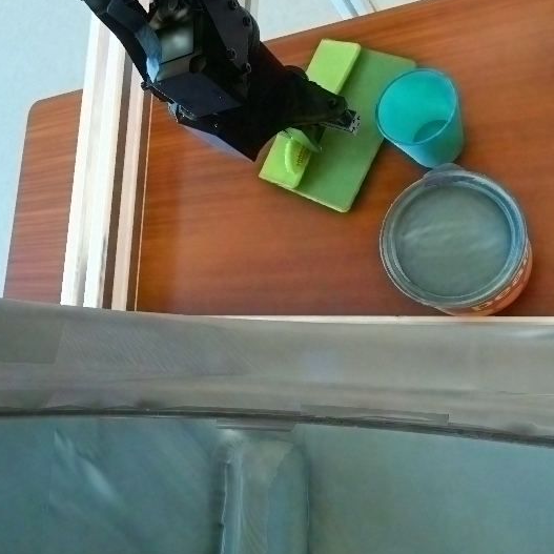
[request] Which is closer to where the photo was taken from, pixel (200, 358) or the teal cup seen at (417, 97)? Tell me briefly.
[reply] Closer: pixel (200, 358)
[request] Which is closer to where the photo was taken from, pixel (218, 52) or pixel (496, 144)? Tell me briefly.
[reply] Closer: pixel (218, 52)
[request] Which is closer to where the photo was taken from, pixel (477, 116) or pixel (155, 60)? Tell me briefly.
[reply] Closer: pixel (155, 60)
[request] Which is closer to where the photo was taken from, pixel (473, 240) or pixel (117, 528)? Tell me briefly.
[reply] Closer: pixel (117, 528)
